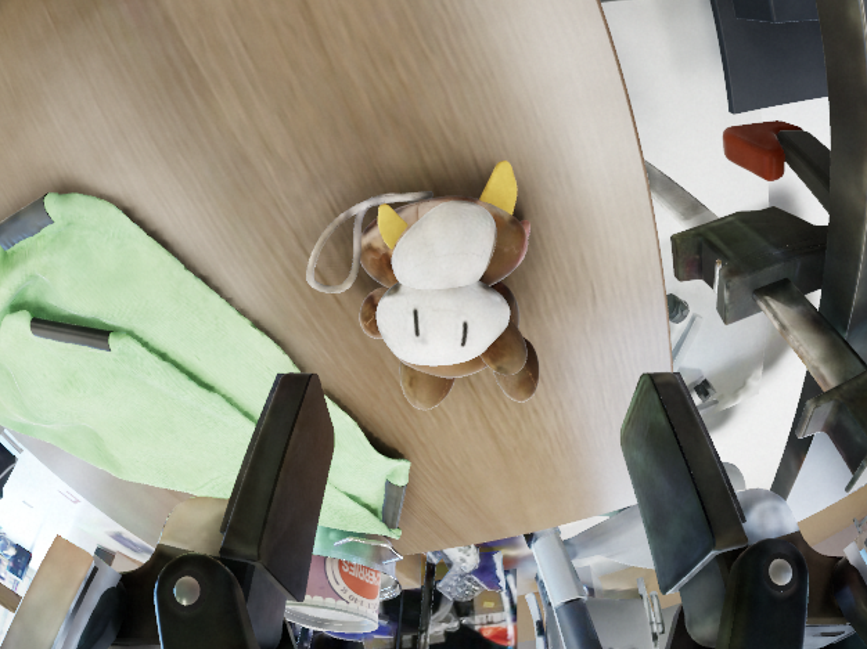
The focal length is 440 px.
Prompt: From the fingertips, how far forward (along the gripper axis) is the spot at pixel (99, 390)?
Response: Around 4.7 cm.

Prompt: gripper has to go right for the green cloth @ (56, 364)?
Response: Nope.

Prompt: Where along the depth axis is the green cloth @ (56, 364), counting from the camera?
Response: Around 15.4 cm.

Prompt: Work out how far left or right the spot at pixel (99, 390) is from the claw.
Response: Left 17.8 cm.

